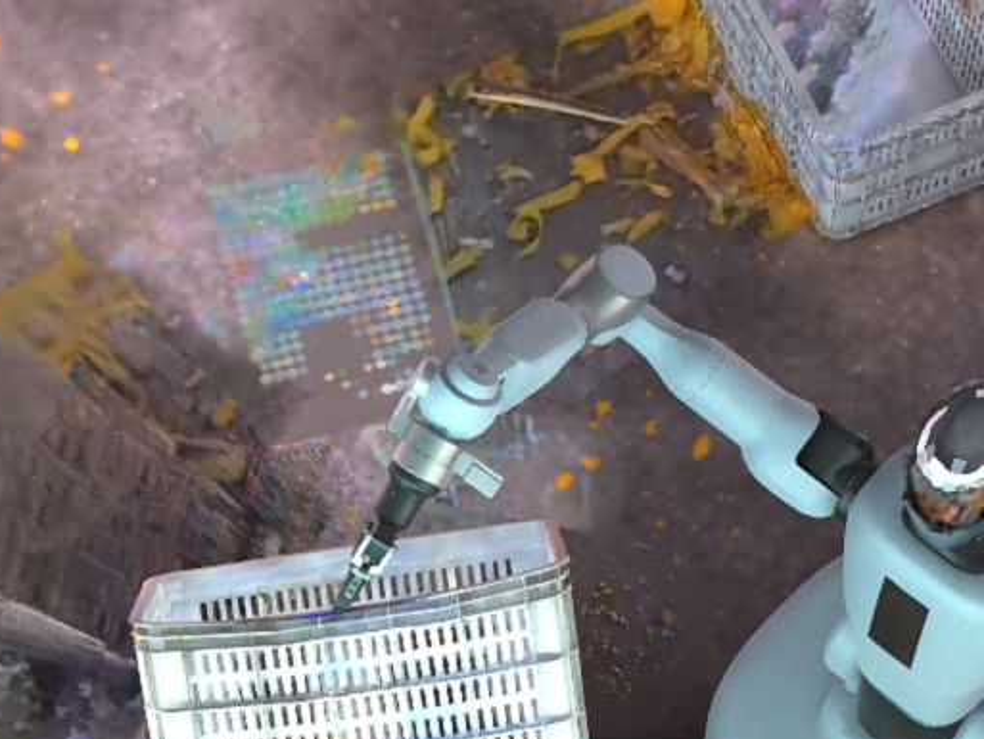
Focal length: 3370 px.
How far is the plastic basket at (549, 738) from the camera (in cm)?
398.1
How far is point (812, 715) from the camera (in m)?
4.683
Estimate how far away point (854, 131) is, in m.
5.412
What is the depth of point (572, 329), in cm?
405.8
